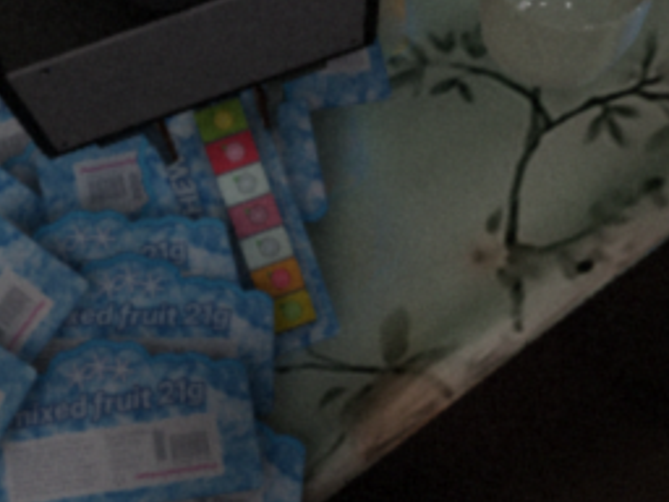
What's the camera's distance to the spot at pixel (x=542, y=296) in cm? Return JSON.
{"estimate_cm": 61.9}
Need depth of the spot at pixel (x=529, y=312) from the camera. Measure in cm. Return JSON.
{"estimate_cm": 61.7}
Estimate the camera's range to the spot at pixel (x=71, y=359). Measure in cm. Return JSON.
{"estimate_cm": 57.8}
